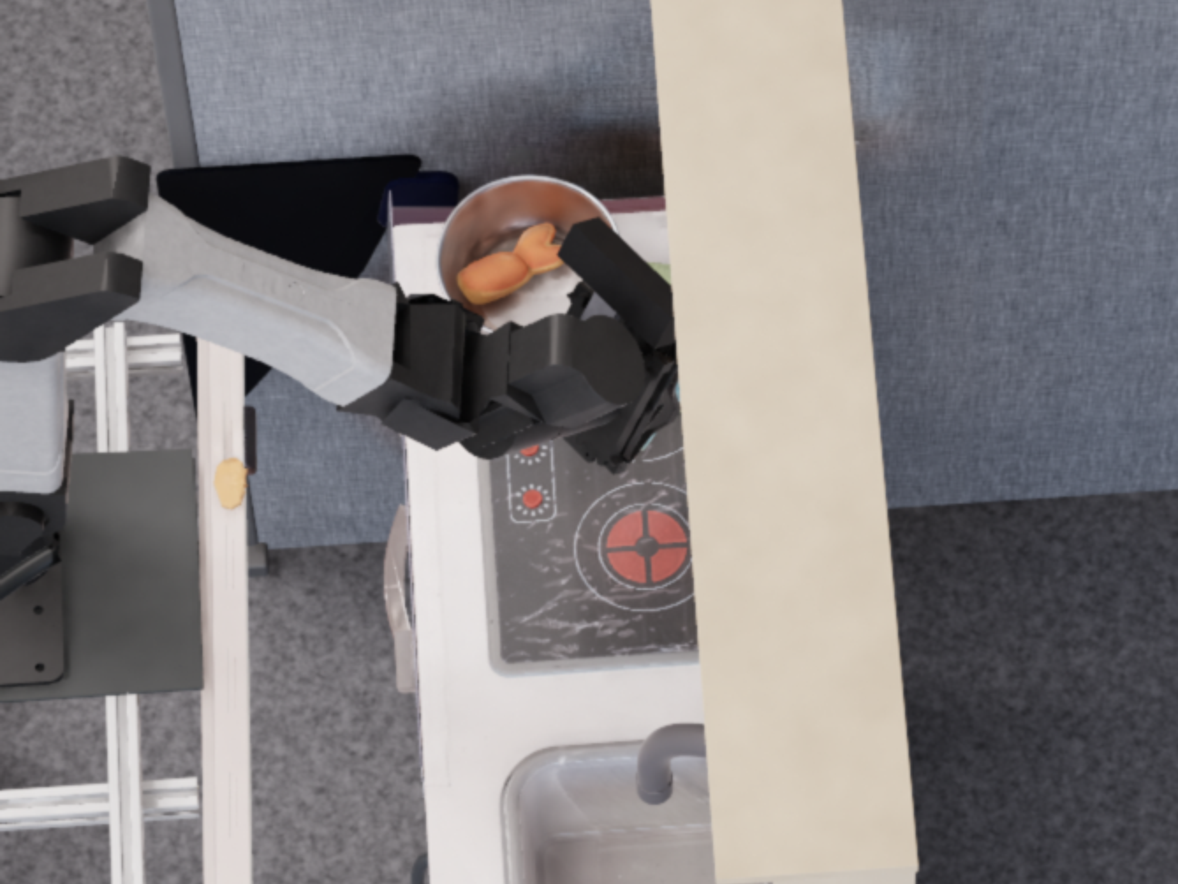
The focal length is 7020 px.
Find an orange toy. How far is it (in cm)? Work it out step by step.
Location: (483, 287)
Opposite edges: (463, 292), (550, 243)
Span in pixels = √((550 - 463)² + (292 - 243)²) = 100 px
Actual span ≈ 6.8 cm
Depth = focal length · actual span / span in pixels = 7020 · 6.8 / 100 = 477.4 cm
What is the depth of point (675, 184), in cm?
409.6
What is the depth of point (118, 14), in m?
5.38
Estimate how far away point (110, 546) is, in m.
4.46
